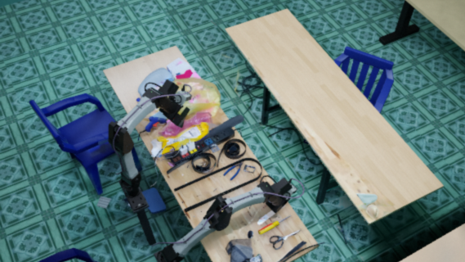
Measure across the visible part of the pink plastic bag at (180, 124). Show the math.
Real size ≈ 30.6 cm
Endpoints: (157, 132), (211, 114)
Size in the image = sqrt((211 - 157)^2 + (132 - 114)^2) = 57 px
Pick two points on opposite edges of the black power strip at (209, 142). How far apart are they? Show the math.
Real size ≈ 38.0 cm
Endpoints: (171, 162), (233, 131)
Size in the image = sqrt((233 - 171)^2 + (162 - 131)^2) = 69 px
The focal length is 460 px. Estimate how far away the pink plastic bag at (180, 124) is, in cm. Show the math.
Depth = focal length * real size / size in the image = 460 * 30.6 / 57 = 246.9 cm
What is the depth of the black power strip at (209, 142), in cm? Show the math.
Depth = focal length * real size / size in the image = 460 * 38.0 / 69 = 253.3 cm
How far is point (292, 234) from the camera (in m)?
2.222
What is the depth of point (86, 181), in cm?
300.2
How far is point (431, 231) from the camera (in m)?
2.872
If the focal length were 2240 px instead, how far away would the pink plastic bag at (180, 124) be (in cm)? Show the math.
Depth = focal length * real size / size in the image = 2240 * 30.6 / 57 = 1202.5 cm
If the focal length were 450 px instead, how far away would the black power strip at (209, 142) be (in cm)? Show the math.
Depth = focal length * real size / size in the image = 450 * 38.0 / 69 = 247.8 cm
